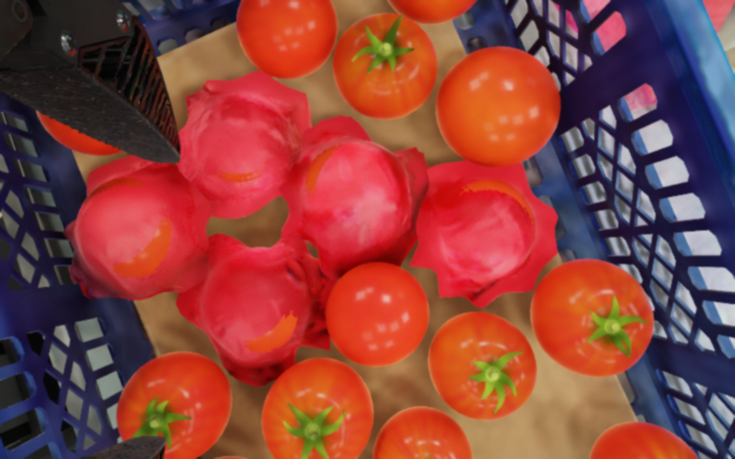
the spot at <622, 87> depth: 24.8 cm
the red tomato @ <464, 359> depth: 27.9 cm
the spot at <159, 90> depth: 15.7 cm
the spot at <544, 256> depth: 32.0 cm
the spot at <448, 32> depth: 34.9 cm
